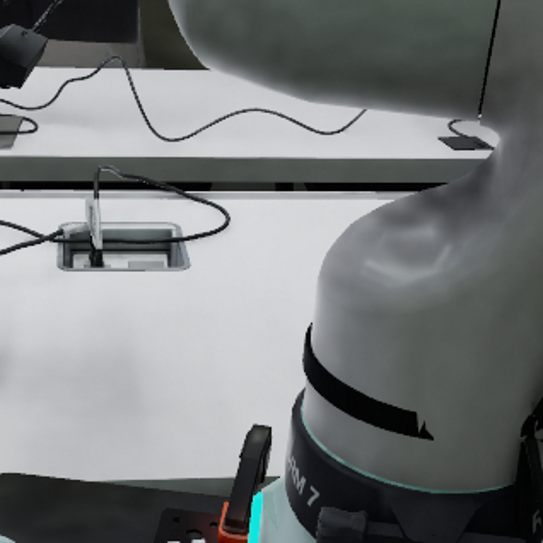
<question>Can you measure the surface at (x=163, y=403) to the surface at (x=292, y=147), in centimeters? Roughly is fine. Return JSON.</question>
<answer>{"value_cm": 86}</answer>
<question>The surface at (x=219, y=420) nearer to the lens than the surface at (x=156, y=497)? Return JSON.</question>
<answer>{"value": false}</answer>
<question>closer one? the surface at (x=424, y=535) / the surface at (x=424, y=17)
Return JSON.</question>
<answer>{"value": "surface at (x=424, y=17)"}</answer>
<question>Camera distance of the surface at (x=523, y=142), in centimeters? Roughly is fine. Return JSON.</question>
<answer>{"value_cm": 35}</answer>
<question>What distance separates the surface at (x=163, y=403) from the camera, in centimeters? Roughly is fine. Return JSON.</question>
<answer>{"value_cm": 89}</answer>
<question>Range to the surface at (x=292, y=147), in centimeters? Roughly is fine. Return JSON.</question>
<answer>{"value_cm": 167}</answer>
